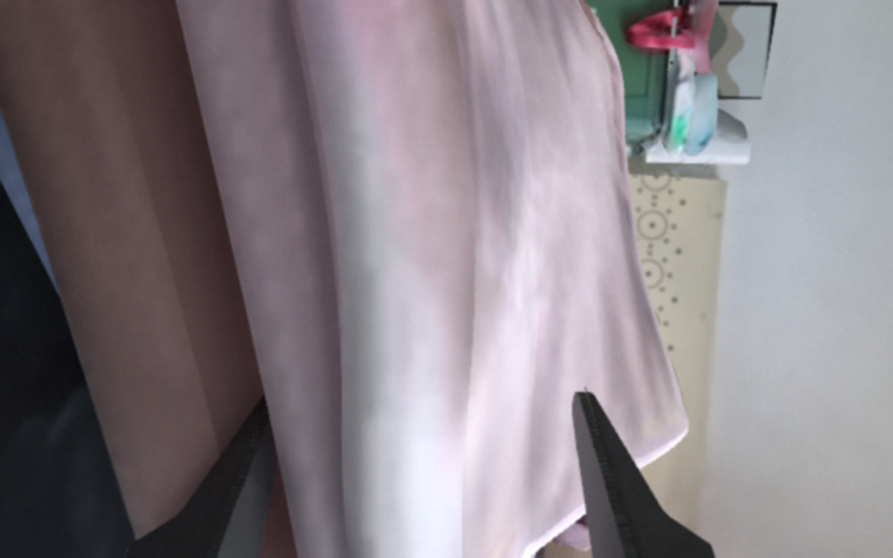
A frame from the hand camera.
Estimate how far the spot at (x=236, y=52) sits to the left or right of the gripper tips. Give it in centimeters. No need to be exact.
left 3cm

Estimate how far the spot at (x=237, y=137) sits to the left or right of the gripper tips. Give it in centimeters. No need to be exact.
left 3cm

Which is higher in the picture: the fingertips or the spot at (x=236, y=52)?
the spot at (x=236, y=52)

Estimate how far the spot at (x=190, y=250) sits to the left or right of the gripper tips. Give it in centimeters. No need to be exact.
left 4cm

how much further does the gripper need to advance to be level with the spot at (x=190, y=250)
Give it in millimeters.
6mm

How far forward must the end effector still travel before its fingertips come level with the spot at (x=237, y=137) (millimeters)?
6mm

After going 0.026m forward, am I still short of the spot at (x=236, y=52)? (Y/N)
N

